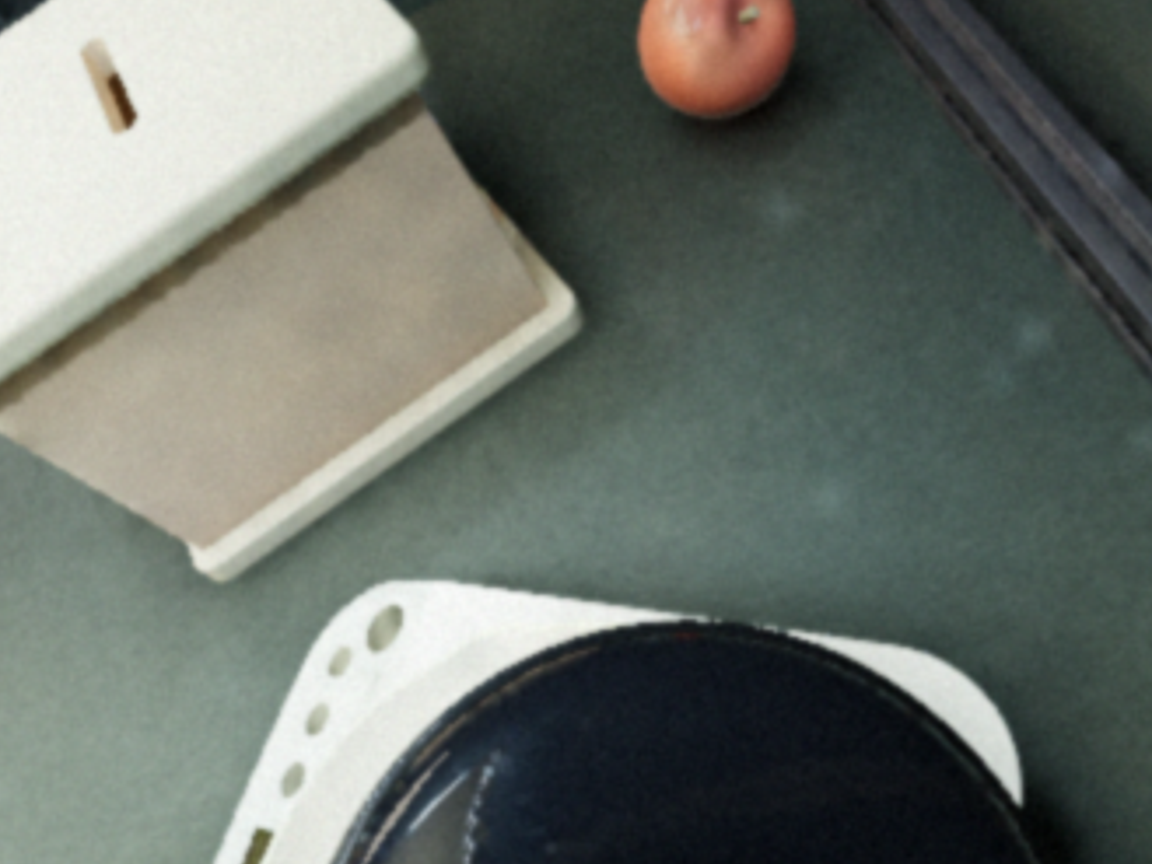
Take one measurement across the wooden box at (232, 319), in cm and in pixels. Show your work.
Actual size ~ 17.8 cm
Opposite edges: (21, 18), (353, 492)
Size in pixels = sqrt((353 - 21)**2 + (492 - 18)**2) = 579 px
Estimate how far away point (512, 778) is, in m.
0.140
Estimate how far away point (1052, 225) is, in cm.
26.0
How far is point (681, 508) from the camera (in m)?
0.260
